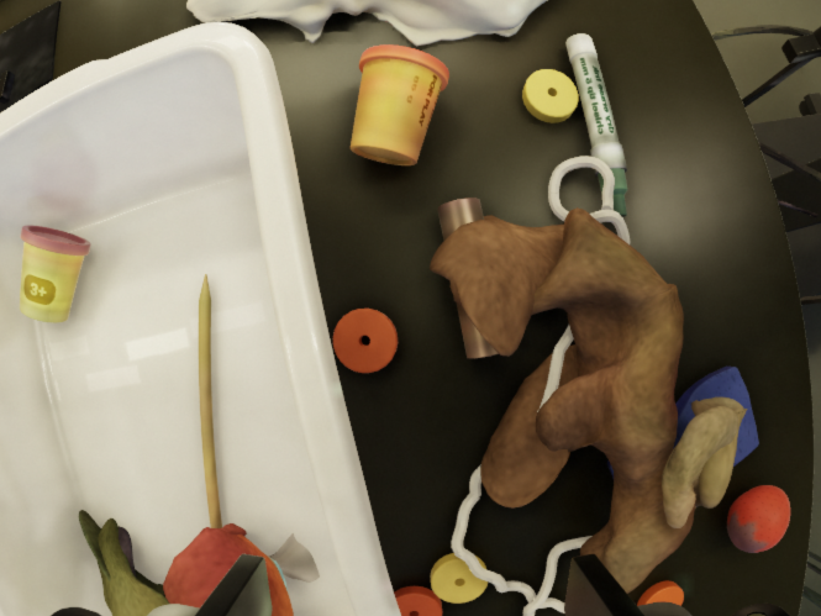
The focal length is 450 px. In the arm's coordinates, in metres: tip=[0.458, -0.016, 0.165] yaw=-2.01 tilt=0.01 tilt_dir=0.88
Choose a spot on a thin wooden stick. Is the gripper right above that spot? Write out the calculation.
Thin wooden stick: pixel (206, 421)
Going straight down, the gripper lands at: (419, 449)
Error right in the image ≈ -0.126 m
Error up in the image ≈ 0.012 m
Image right, in the arm's axes = (cos(yaw), sin(yaw)) = (cos(-2.01), sin(-2.01)) = (-0.425, -0.905)
Image up, in the arm's axes = (-sin(yaw), cos(yaw)) = (0.905, -0.425)
Move = error right · image right + error up · image up = -0.126 · (-0.425, -0.905) + 0.012 · (0.905, -0.425) = (0.064, 0.109) m
Target = tip + move = (0.458, -0.016) + (0.064, 0.109) = (0.522, 0.093) m
Distance to move = √(0.064² + 0.109²) = 0.126 m
Lined up (within 0.02 m)? 0.126 ≥ 0.02, so no
